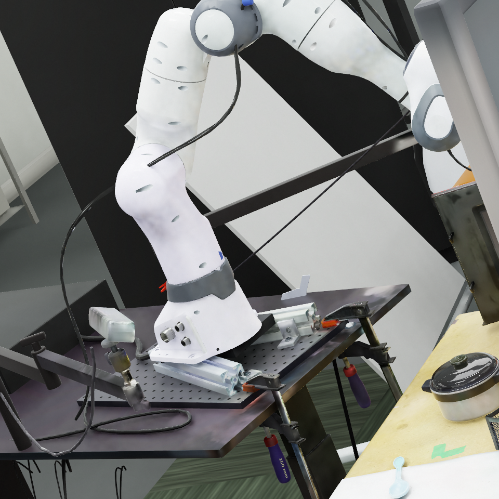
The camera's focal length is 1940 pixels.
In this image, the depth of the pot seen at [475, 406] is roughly 3.22 meters.
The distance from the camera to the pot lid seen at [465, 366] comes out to 3.25 meters.
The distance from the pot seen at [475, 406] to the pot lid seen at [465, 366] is 0.07 meters.
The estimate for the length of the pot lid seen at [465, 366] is 0.12 meters.
